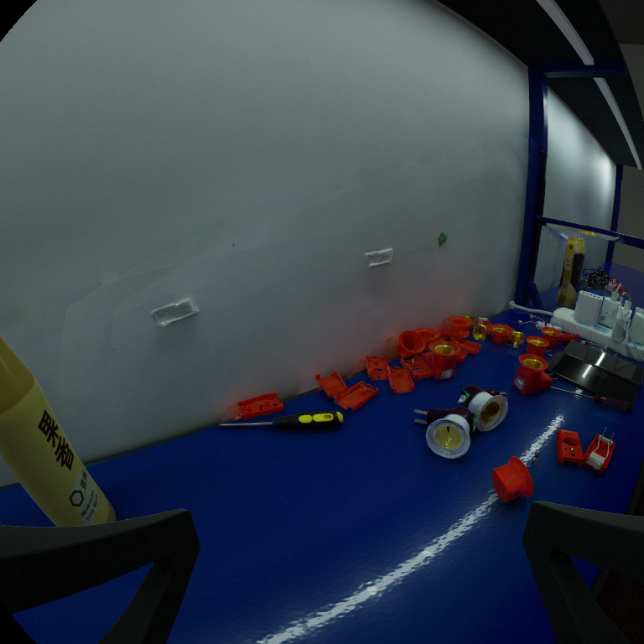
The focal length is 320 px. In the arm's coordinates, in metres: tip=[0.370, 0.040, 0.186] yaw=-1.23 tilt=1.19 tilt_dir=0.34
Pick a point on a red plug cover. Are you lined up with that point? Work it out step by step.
Red plug cover: pixel (564, 442)
Where the gripper would land if lowered straight down: (358, 640)
Offset right in the picture ≈ 0.229 m
Offset up in the picture ≈ 0.172 m
Picture right, in the arm's axes = (cos(yaw), sin(yaw)) = (cos(-1.23), sin(-1.23)) = (0.334, -0.942)
Picture up, in the arm's axes = (-sin(yaw), cos(yaw)) = (0.942, 0.334)
Move = offset right * picture right + offset up * picture up = 0.229 * (0.334, -0.942) + 0.172 * (0.942, 0.334) = (0.239, -0.158) m
Target = tip + move = (0.370, 0.040) + (0.239, -0.158) = (0.609, -0.118) m
Length of the move = sqrt(0.239^2 + (-0.158)^2) = 0.287 m
Lined up (within 0.02 m)? 0.287 >= 0.02, so no
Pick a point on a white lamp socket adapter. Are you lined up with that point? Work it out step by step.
White lamp socket adapter: pixel (483, 404)
Where the gripper would land if lowered straight down: (358, 640)
Offset right in the picture ≈ 0.132 m
Offset up in the picture ≈ 0.216 m
Picture right, in the arm's axes = (cos(yaw), sin(yaw)) = (cos(-1.23), sin(-1.23)) = (0.334, -0.942)
Picture up, in the arm's axes = (-sin(yaw), cos(yaw)) = (0.942, 0.334)
Move = offset right * picture right + offset up * picture up = 0.132 * (0.334, -0.942) + 0.216 * (0.942, 0.334) = (0.248, -0.052) m
Target = tip + move = (0.370, 0.040) + (0.248, -0.052) = (0.618, -0.012) m
Length of the move = sqrt(0.248^2 + (-0.052)^2) = 0.253 m
Lined up (within 0.02 m)? 0.253 >= 0.02, so no
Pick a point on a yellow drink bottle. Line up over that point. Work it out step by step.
Yellow drink bottle: pixel (30, 443)
Where the gripper would land if lowered straight down: (358, 640)
Offset right in the picture ≈ -0.220 m
Offset up in the picture ≈ 0.033 m
Picture right, in the arm's axes = (cos(yaw), sin(yaw)) = (cos(-1.23), sin(-1.23)) = (0.334, -0.942)
Picture up, in the arm's axes = (-sin(yaw), cos(yaw)) = (0.942, 0.334)
Move = offset right * picture right + offset up * picture up = -0.220 * (0.334, -0.942) + 0.033 * (0.942, 0.334) = (-0.042, 0.218) m
Target = tip + move = (0.370, 0.040) + (-0.042, 0.218) = (0.328, 0.258) m
Length of the move = sqrt((-0.042)^2 + 0.218^2) = 0.222 m
Lined up before moving (within 0.02 m)? 0.222 >= 0.02, so no
